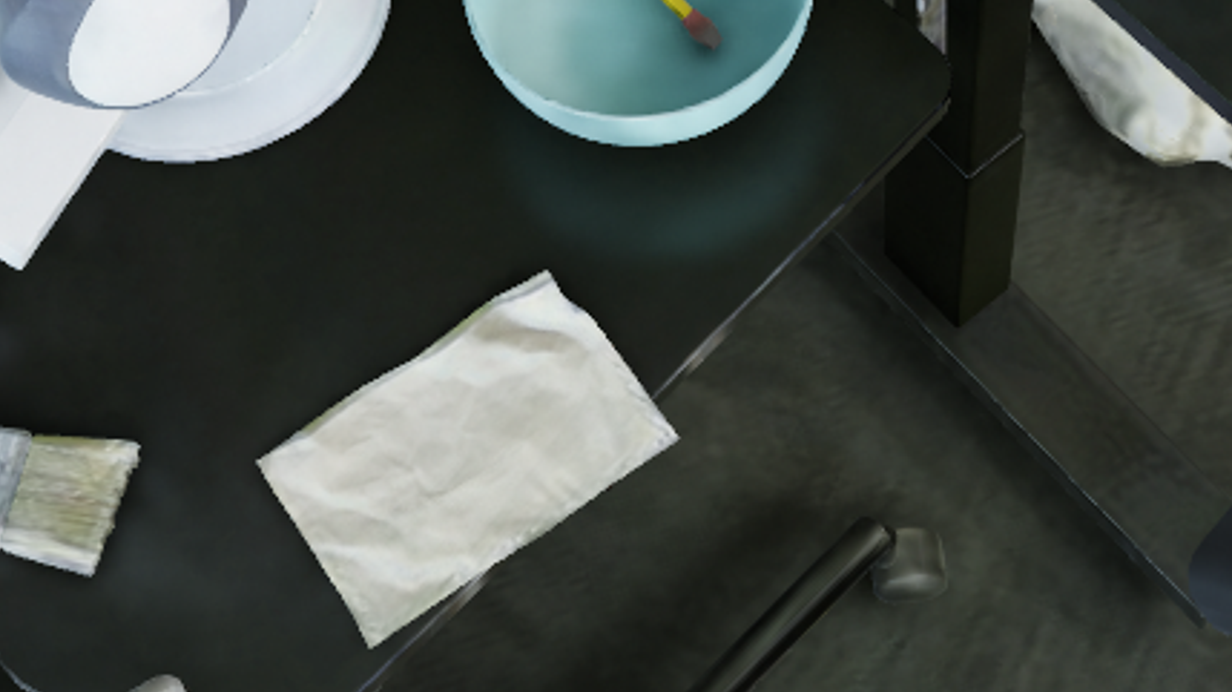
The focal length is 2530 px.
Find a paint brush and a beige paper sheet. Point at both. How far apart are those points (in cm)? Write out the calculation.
Paint brush: pixel (81, 501), depth ~ 114.7 cm
Beige paper sheet: pixel (483, 417), depth ~ 116.1 cm
Offset across the image ~ 18.5 cm
Depth offset = 116.1 - 114.7 = 1.4 cm
Distance = sqrt(offset across the image**2 + depth offset**2) = sqrt(18.5**2 + 1.4**2) = 18.6 cm
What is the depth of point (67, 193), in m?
1.051
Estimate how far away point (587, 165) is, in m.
1.230
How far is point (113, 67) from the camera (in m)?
0.945
